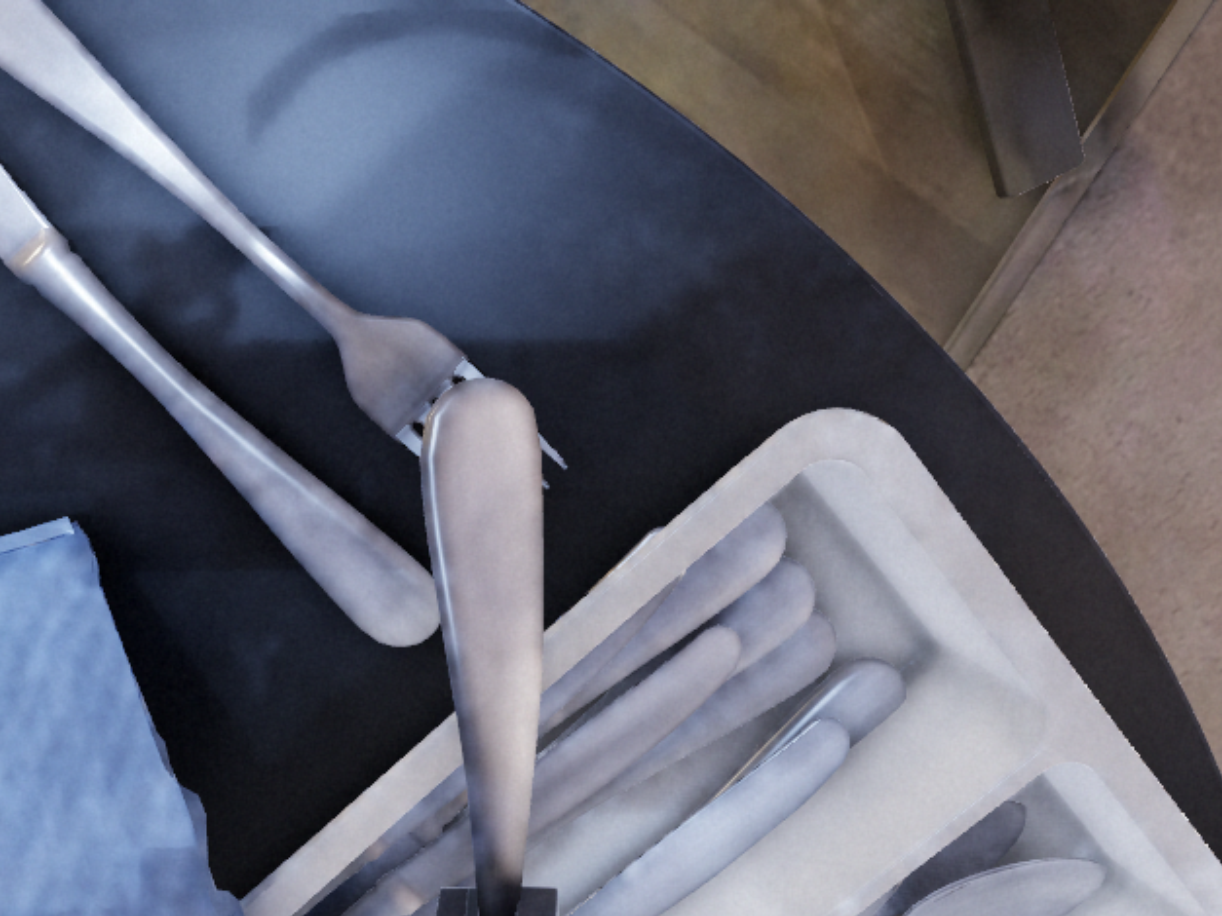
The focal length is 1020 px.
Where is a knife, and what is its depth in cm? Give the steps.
Pixel: (620, 897)
Edge pixels: (682, 824), (719, 873)
Span in the image = sqrt((719 - 682)^2 + (873 - 824)^2) = 61 px
True span: about 1.6 cm
Distance = focal length * true span / span in the image = 1020 * 1.6 / 61 = 26.8 cm
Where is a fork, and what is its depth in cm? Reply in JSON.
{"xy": [34, 45], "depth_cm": 19.5}
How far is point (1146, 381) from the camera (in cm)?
104.2
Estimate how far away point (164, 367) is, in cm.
21.4
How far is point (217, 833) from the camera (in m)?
0.255
